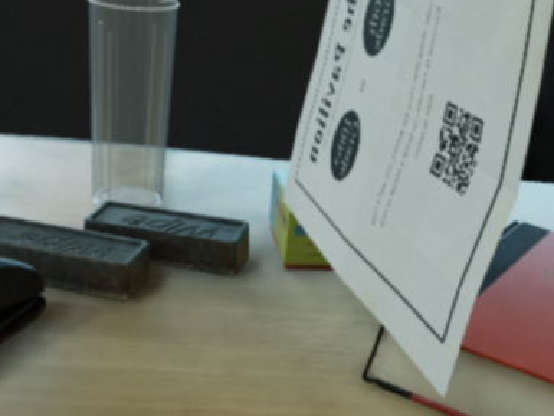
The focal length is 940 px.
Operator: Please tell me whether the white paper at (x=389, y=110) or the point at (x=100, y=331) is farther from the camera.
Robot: The point at (x=100, y=331)
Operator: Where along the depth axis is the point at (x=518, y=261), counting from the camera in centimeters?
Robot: 69.6 cm
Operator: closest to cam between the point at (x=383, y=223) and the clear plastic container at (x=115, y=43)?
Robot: The point at (x=383, y=223)
